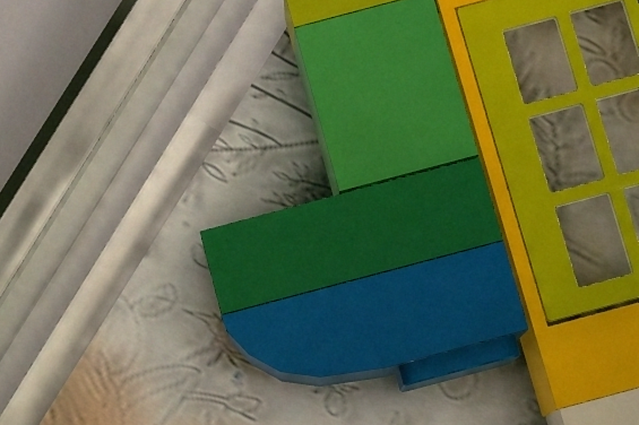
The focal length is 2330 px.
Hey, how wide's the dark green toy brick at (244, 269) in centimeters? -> 1.9 cm
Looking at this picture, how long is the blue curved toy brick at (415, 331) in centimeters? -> 6.0 cm
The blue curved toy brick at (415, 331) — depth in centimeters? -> 50.8 cm
